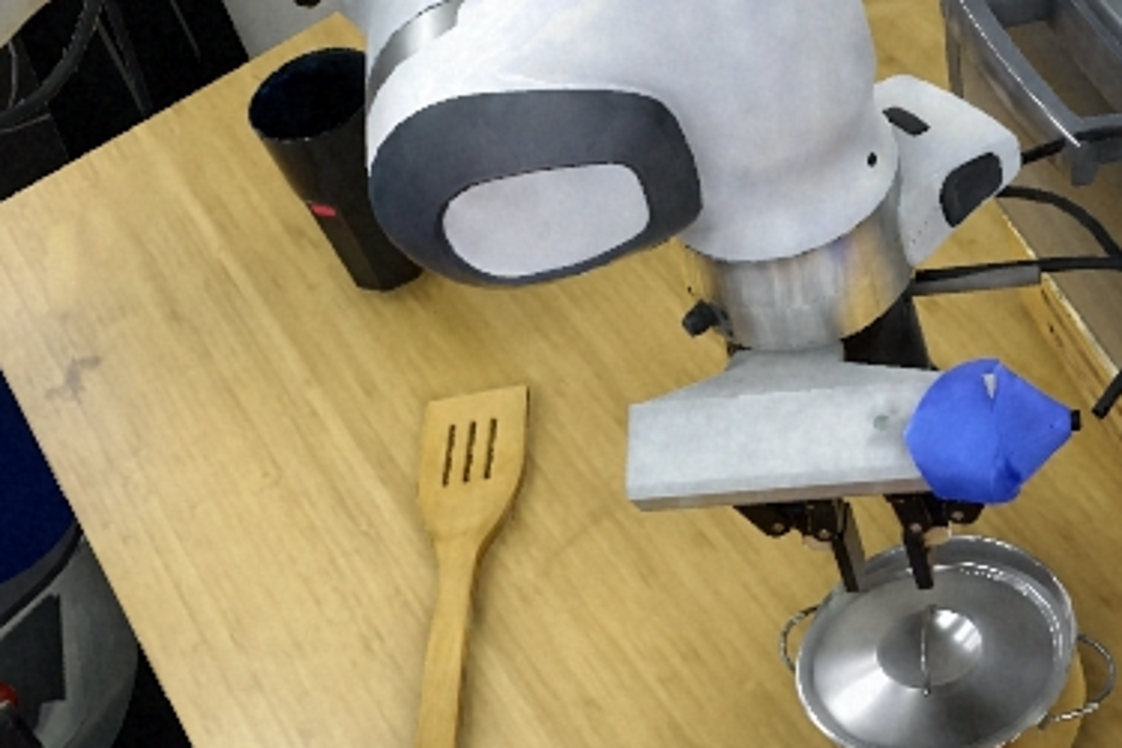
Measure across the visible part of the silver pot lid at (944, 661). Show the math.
Actual size ≈ 11.9 cm
Edge pixels: (796, 661), (1067, 661)
Apparent size = 1067 − 796 = 271 px
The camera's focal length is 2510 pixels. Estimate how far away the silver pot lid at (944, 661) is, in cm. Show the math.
Distance = focal length × actual size ÷ apparent size = 2510 × 11.9 ÷ 271 = 110.2 cm
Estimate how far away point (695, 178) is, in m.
0.846
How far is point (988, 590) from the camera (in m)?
1.120
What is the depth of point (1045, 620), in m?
1.102
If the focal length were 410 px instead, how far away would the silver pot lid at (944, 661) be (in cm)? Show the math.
Distance = focal length × actual size ÷ apparent size = 410 × 11.9 ÷ 271 = 18.0 cm
